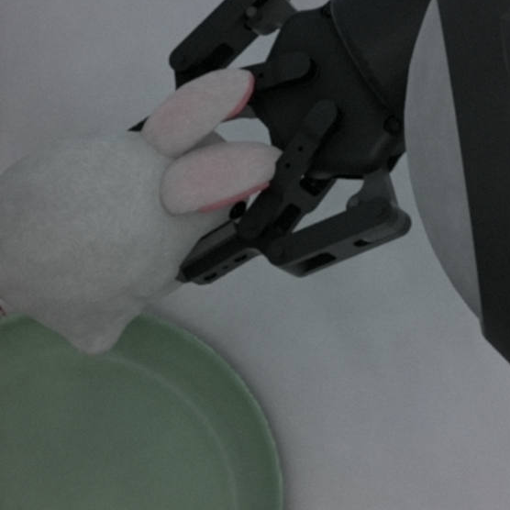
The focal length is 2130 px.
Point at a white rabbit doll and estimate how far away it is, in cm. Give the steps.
Pixel: (159, 192)
Endpoints: (7, 303), (253, 87)
Apparent size = sqrt((253 - 7)^2 + (303 - 87)^2) = 327 px
True size: about 14.0 cm
Distance = focal length * true size / apparent size = 2130 * 14.0 / 327 = 91.2 cm
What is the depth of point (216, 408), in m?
1.066
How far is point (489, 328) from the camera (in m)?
0.411
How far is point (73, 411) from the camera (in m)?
1.065
